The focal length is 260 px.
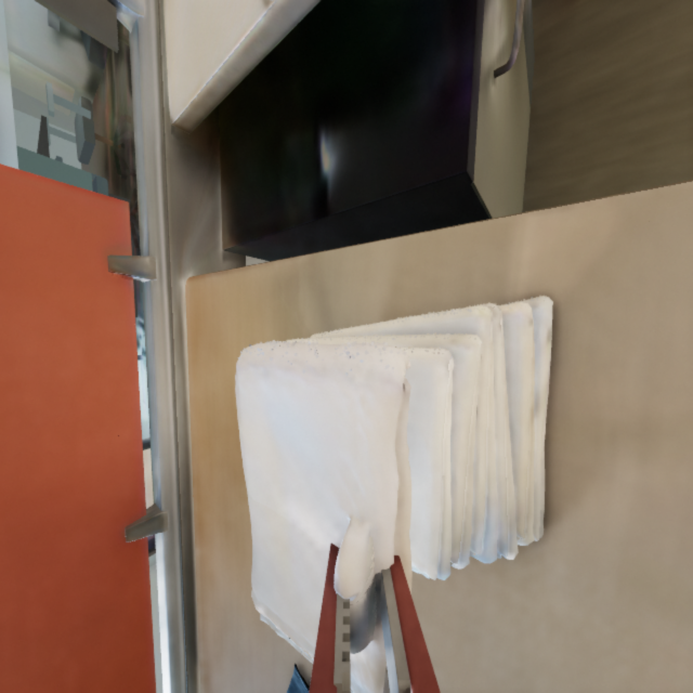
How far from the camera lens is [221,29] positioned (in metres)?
0.417

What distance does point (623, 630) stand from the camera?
0.583 feet

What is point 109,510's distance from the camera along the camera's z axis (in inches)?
22.61

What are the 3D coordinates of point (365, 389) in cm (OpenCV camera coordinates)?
(0.6, 1.4, 8.5)

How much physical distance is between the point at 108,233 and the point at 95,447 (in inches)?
17.94

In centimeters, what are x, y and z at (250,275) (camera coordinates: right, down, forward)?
(-16.0, -11.9, 43.0)

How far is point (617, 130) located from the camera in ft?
2.175

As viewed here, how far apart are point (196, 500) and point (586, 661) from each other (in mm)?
719

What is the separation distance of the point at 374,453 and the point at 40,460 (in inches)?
29.04

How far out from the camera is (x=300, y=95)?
457 millimetres

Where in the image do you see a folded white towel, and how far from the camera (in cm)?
[440, 322], 18.5 cm

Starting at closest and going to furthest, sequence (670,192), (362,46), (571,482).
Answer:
(670,192)
(571,482)
(362,46)

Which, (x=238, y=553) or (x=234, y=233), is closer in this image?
(x=238, y=553)

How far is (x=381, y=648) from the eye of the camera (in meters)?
0.097

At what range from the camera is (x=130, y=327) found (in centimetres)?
58.1

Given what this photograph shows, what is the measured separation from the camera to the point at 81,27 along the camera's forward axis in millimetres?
494

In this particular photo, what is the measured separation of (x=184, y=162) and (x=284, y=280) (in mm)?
501

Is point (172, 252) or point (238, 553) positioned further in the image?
point (172, 252)
